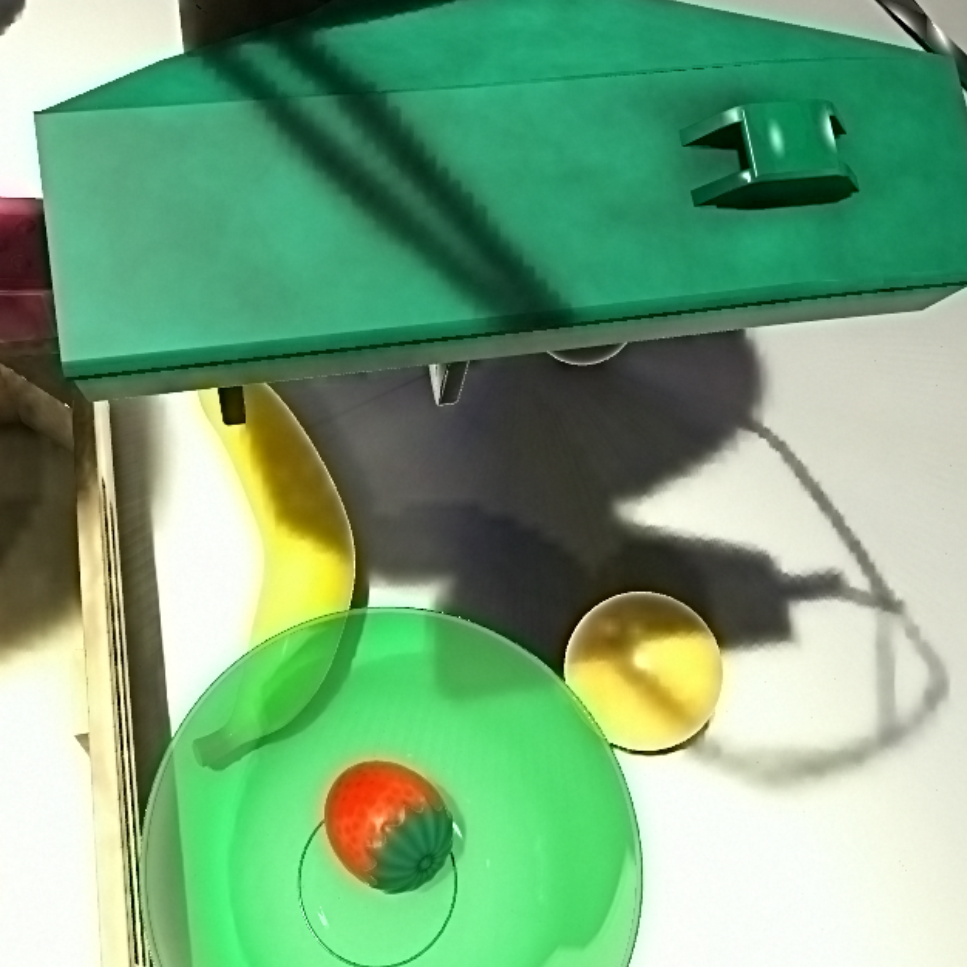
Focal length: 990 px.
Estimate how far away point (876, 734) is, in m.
0.415
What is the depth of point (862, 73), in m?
0.143
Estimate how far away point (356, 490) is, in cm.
44.5
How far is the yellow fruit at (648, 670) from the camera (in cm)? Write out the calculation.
Real span: about 5.9 cm
Opposite edges: (599, 604), (695, 733)
Span in the image = sqrt((695 - 599)^2 + (733 - 604)^2) = 161 px
Depth = focal length * real span / span in the image = 990 * 5.9 / 161 = 36.3 cm
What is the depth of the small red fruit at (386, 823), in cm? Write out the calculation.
Real span: about 4.8 cm
Opposite edges: (338, 775), (437, 874)
Span in the image = sqrt((437 - 338)^2 + (874 - 775)^2) = 140 px
Depth = focal length * real span / span in the image = 990 * 4.8 / 140 = 33.9 cm
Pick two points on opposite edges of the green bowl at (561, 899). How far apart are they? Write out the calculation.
Real span: about 15.1 cm
Opposite edges: (139, 875), (642, 875)
Span in the image = 642 - 139 = 503 px
